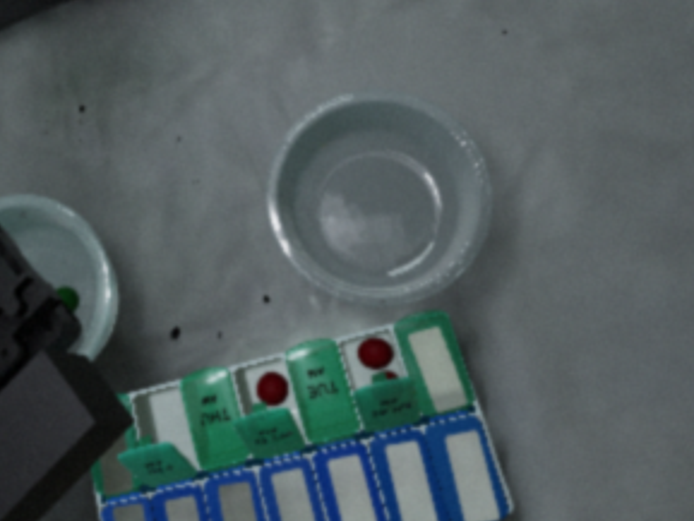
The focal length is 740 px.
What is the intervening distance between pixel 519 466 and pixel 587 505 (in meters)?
0.03

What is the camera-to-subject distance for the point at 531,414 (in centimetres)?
38.5

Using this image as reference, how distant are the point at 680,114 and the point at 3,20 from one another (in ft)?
1.24

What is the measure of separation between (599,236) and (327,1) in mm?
189

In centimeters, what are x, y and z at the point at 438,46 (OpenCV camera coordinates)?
(4.9, -11.9, 40.9)

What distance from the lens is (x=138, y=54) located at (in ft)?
1.36

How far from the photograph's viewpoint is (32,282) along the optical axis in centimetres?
23.6

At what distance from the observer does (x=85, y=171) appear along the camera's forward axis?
40.6 centimetres

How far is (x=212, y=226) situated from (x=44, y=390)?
0.715ft

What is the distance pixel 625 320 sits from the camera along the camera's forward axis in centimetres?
39.1

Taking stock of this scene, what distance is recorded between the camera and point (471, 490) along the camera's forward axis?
1.155ft

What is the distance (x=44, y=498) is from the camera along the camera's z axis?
0.20m

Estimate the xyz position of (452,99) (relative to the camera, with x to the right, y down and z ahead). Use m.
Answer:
(0.055, -0.088, 0.406)

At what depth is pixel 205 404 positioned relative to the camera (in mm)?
358
